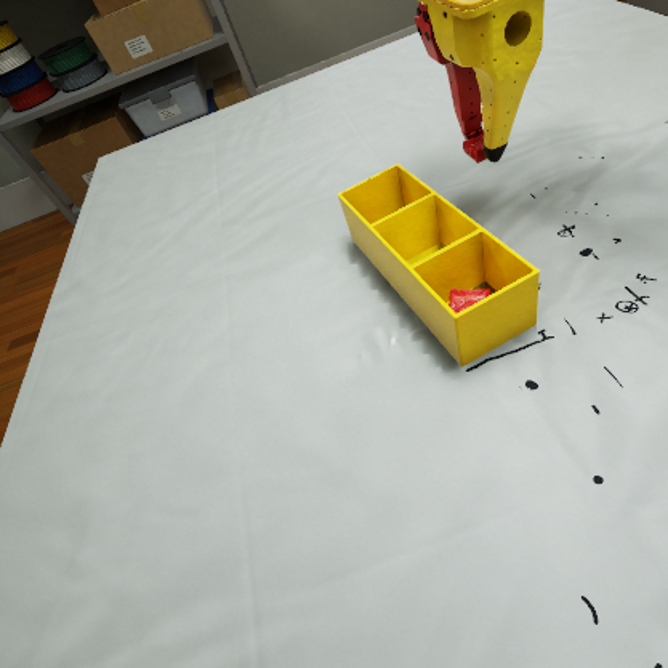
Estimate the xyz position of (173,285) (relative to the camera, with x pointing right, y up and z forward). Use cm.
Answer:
(-12.8, 3.9, 36.6)

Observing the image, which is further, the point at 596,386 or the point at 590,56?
the point at 590,56

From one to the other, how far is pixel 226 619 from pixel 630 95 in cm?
45.2

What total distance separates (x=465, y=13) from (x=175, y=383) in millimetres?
259

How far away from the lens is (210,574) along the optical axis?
210 mm

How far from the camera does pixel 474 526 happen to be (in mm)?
188

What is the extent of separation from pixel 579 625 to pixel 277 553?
12.2 centimetres

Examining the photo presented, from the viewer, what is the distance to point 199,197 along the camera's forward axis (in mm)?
451

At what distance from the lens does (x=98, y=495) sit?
25.7 cm

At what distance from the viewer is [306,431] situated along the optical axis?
0.795 ft

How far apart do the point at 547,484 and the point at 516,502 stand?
0.050 feet

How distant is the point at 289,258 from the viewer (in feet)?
1.130

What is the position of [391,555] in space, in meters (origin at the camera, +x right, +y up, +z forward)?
(0.025, -0.093, 0.191)

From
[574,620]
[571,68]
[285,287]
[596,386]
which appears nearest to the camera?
[574,620]

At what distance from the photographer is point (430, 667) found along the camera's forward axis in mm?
164

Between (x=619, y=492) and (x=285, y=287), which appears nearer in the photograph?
(x=619, y=492)

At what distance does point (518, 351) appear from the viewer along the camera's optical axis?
234 mm
